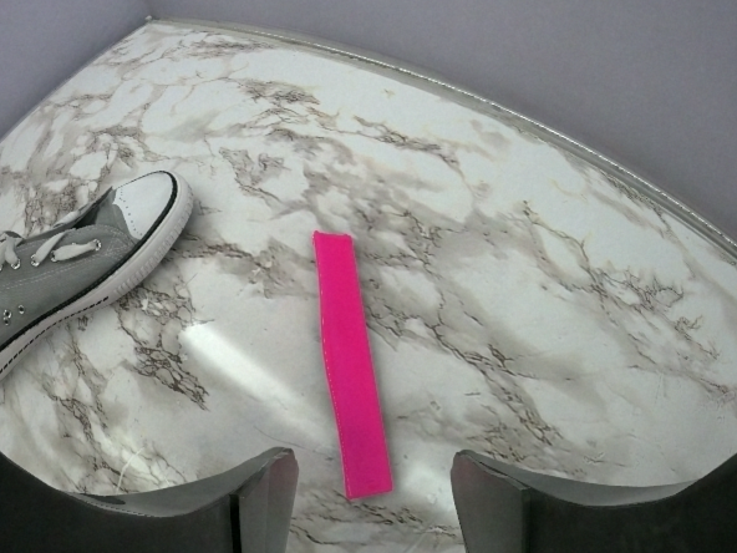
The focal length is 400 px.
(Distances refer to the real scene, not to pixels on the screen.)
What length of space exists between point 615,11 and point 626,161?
5.76 inches

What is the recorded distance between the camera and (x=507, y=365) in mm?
226

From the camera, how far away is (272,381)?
22.6 centimetres

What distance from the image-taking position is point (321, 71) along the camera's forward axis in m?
0.377

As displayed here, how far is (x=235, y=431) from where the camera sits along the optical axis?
21.2 cm

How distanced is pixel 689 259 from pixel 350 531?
32.1 centimetres

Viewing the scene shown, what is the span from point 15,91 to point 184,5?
1.012 feet

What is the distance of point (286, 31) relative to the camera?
437 millimetres

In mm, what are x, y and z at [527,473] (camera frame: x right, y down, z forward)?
(34, 42, 74)

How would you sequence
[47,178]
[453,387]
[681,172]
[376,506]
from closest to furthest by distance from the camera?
[376,506]
[453,387]
[681,172]
[47,178]

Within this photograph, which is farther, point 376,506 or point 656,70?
point 656,70

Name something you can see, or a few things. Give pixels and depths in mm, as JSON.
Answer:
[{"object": "grey shoe", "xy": [159, 206], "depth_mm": 250}, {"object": "pink bar", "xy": [347, 374], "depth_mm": 213}]

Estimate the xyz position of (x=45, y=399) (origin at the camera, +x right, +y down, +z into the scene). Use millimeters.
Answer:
(-238, 89, 218)

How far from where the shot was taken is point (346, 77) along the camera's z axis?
369 millimetres

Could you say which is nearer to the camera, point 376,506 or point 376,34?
point 376,506

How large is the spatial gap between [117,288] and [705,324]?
1.434ft

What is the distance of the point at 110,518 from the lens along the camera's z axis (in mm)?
28

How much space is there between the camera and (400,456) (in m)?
0.204
